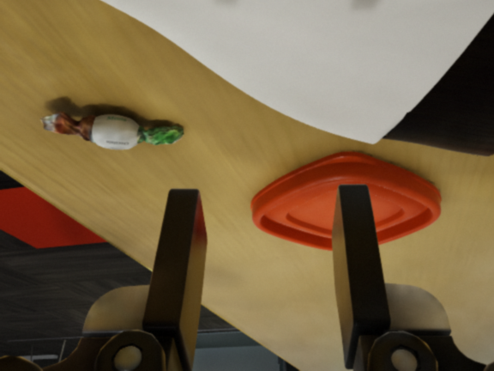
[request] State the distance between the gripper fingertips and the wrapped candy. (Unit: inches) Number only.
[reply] 5.6
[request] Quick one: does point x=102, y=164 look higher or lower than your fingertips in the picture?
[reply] higher
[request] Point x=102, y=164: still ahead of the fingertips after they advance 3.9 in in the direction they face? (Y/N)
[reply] Y
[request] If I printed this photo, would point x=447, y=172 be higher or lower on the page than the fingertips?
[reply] higher
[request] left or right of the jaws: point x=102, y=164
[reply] left
